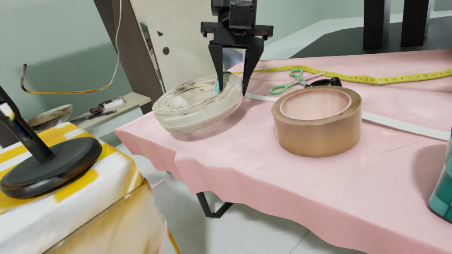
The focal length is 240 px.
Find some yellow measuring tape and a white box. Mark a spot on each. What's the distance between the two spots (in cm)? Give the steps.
Yellow measuring tape: pixel (440, 73), depth ≈ 35.0 cm
White box: pixel (117, 103), depth ≈ 101.2 cm
Difference in the image plane ≈ 78.6 cm
Depth difference = 101.2 - 35.0 = 66.2 cm
Total distance = sqrt(difference in the image plane^2 + depth difference^2) = sqrt(78.6^2 + 66.2^2) = 102.8 cm
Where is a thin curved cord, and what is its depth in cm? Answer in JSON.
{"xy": [78, 92], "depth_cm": 32.9}
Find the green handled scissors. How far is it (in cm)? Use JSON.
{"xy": [300, 80], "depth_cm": 46.2}
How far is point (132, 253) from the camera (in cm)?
30.3
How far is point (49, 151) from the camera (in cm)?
28.6
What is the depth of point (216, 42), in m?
0.327
